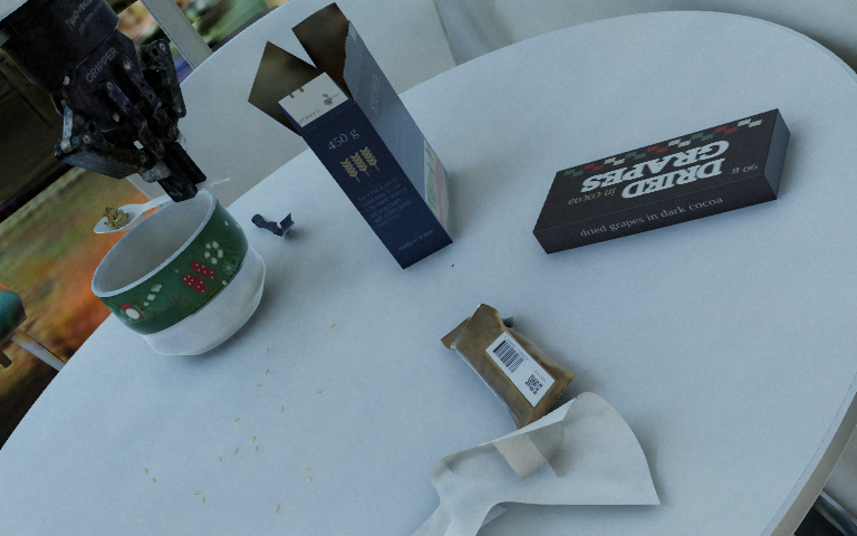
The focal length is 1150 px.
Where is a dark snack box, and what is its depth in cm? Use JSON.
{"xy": [718, 156], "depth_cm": 67.5}
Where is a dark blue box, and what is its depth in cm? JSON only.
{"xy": [367, 165], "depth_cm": 78.5}
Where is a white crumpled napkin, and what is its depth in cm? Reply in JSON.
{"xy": [596, 442], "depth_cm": 56.1}
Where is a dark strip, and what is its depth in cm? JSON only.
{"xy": [259, 221], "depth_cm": 104.2}
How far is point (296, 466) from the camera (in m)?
0.718
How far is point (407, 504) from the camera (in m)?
0.629
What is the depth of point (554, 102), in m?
0.898
